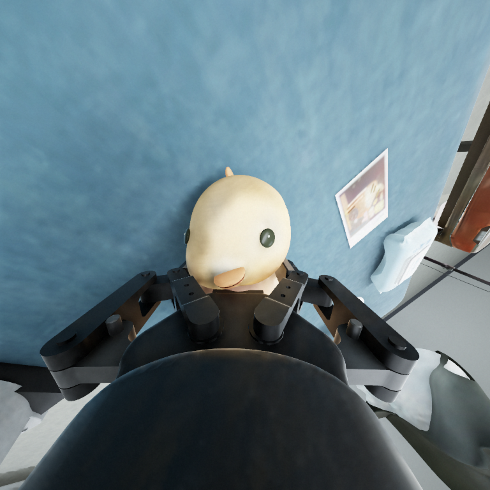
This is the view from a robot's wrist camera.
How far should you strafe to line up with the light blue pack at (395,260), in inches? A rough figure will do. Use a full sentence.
To line the gripper up with the light blue pack at (395,260), it needs to move 13 in to the right.
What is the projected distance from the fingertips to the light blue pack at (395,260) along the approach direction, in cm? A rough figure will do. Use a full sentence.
The approach depth from the fingertips to the light blue pack at (395,260) is about 14 cm.
